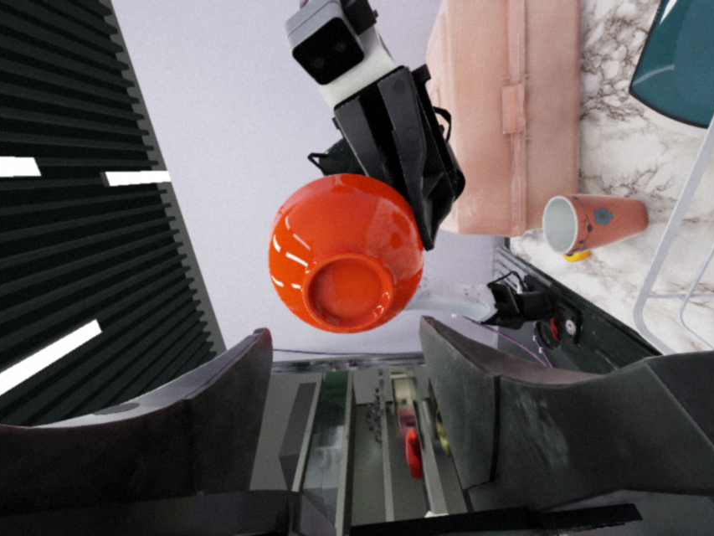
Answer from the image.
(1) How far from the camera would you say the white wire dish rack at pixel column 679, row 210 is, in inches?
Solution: 9.4 inches
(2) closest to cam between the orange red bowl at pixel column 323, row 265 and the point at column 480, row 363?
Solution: The point at column 480, row 363
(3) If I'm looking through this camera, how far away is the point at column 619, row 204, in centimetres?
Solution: 38.4 centimetres
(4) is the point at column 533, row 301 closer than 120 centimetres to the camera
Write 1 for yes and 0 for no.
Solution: 1
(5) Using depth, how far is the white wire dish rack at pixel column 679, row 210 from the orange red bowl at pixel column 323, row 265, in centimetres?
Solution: 29.5 centimetres
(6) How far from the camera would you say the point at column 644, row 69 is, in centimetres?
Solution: 33.7 centimetres
